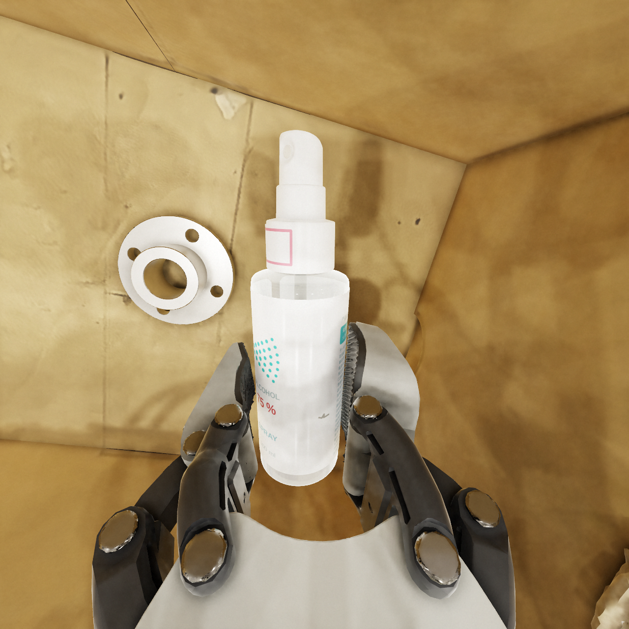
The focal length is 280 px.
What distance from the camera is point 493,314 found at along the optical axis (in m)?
0.112

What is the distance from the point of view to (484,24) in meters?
0.062

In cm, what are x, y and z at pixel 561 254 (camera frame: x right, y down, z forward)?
(8.1, -2.0, 9.0)

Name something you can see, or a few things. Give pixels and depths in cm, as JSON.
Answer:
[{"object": "spray bottle", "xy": [305, 454], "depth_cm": 11.7}, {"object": "metal flange", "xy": [172, 233], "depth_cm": 13.7}]

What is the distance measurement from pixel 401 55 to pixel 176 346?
0.164 meters

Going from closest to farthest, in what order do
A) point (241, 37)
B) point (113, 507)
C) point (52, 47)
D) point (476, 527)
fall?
point (476, 527), point (241, 37), point (52, 47), point (113, 507)

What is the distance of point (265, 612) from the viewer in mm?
50

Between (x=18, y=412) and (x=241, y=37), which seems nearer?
(x=241, y=37)

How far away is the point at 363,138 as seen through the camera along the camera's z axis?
0.138 metres

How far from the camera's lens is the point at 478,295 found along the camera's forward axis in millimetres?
122

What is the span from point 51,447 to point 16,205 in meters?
0.142

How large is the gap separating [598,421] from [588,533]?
2.8 centimetres

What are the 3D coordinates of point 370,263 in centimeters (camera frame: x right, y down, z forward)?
(3.2, -3.0, 15.9)

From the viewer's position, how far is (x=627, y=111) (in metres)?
0.079

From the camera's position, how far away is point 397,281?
0.539 ft

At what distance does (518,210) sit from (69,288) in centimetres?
21.6

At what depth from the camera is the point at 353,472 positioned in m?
0.090

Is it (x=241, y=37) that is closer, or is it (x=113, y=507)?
(x=241, y=37)
